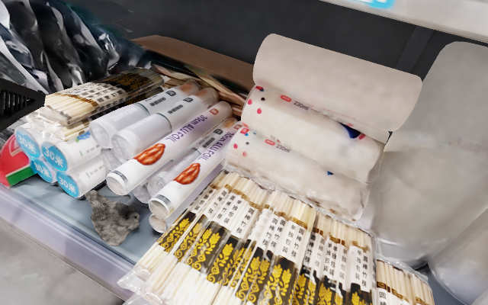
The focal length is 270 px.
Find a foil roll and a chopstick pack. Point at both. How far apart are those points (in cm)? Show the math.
Foil roll: pixel (179, 192), depth ≈ 37.4 cm
Chopstick pack: pixel (56, 110), depth ≈ 37.8 cm
Gap in the image plane ≈ 21.0 cm
Depth gap = 37.8 - 37.4 = 0.4 cm
Distance = √(gap in the image plane² + depth gap²) = √(21.0² + 0.4²) = 21.0 cm
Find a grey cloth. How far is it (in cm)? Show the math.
Pixel: (113, 215)
Opposite edges: (94, 227), (120, 202)
Size in the image = √((120 - 94)² + (227 - 202)²) = 36 px
True size ≈ 5.4 cm
Distance = focal length · true size / size in the image = 270 · 5.4 / 36 = 40.5 cm
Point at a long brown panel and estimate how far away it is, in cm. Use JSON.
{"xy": [207, 56], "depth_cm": 59.6}
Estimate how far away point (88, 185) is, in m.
0.446
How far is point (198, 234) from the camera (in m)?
0.341
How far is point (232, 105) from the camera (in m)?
0.592
